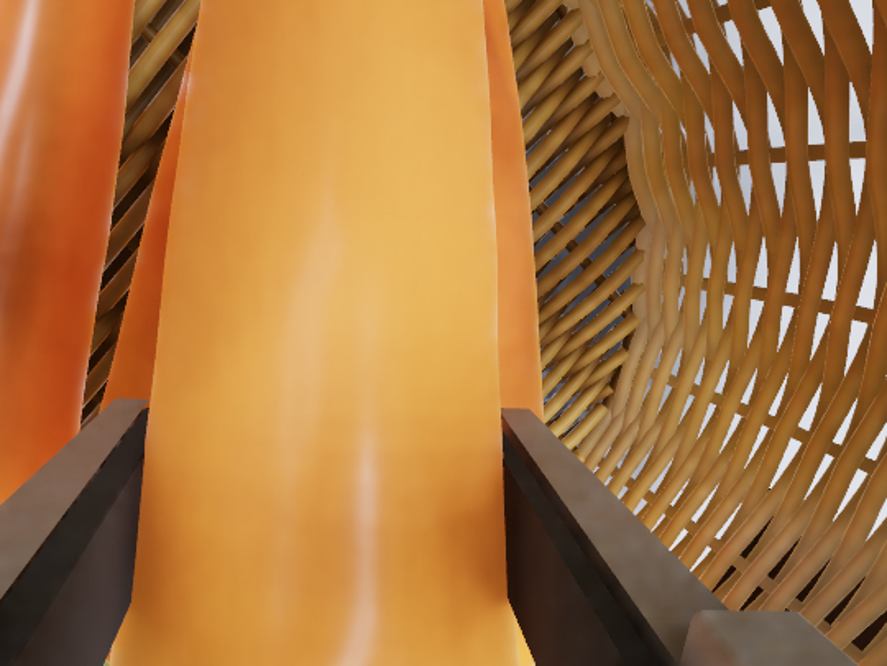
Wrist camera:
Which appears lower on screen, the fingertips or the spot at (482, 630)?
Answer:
the spot at (482, 630)
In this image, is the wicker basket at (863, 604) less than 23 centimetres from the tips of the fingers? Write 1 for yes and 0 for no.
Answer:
1
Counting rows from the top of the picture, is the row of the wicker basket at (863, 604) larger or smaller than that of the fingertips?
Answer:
larger
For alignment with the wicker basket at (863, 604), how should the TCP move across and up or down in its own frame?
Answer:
right: 9.7 centimetres / down: 4.0 centimetres
